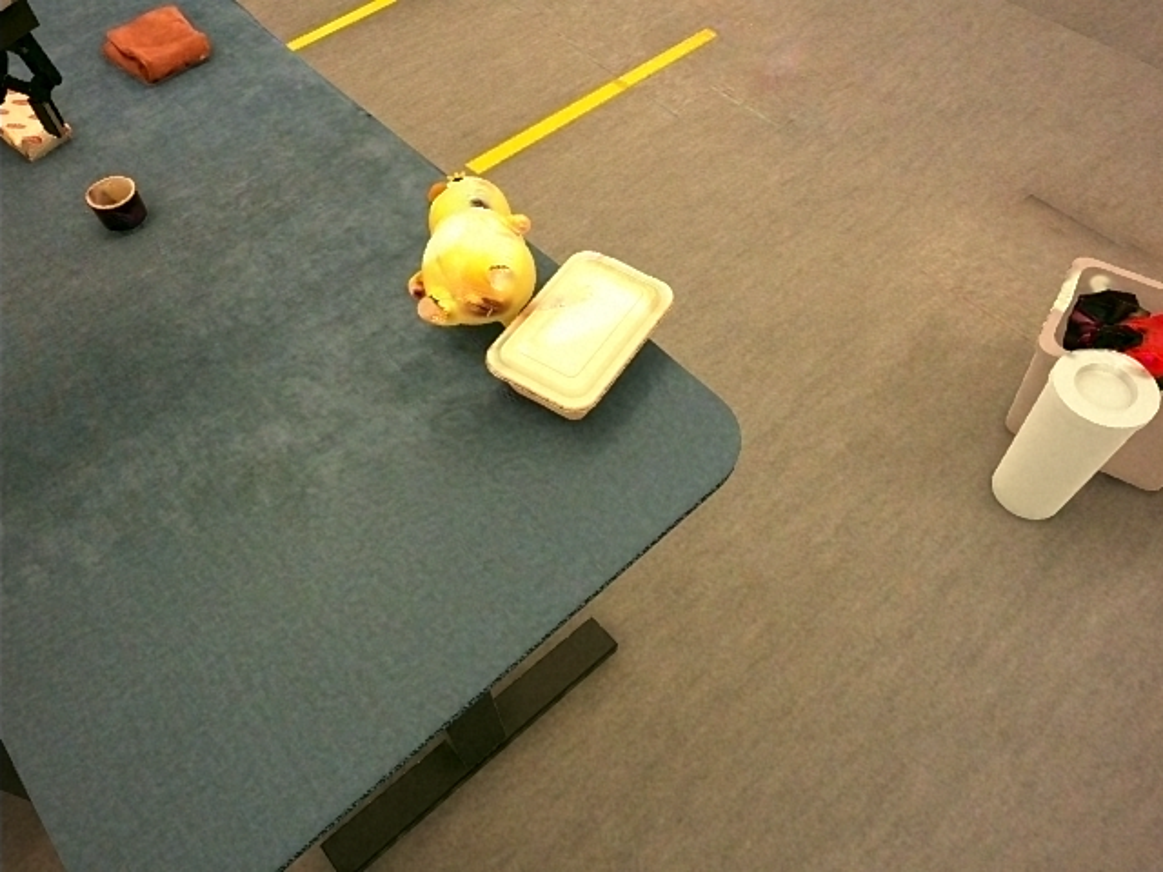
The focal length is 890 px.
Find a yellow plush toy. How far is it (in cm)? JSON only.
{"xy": [498, 266], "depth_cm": 90.5}
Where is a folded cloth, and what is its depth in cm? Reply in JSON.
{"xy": [164, 44], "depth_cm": 129.5}
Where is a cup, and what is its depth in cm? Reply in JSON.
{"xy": [120, 198], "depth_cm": 112.6}
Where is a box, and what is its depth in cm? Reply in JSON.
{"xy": [580, 331], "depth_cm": 91.2}
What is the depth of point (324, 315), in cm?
102.1
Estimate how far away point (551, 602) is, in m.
0.82
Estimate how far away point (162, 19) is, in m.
1.34
